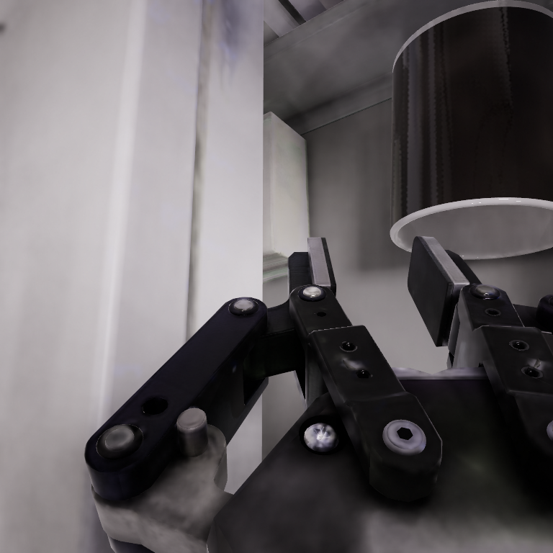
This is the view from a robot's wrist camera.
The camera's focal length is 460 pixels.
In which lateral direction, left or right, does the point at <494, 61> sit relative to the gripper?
right
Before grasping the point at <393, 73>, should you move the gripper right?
yes
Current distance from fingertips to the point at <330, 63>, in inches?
around 8.5 inches
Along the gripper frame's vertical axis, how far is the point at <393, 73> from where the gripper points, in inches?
up: 2.1 inches
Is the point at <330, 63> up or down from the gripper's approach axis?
up
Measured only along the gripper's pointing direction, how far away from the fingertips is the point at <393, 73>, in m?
around 0.128 meters
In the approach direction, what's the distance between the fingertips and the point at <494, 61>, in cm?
around 7.5 centimeters
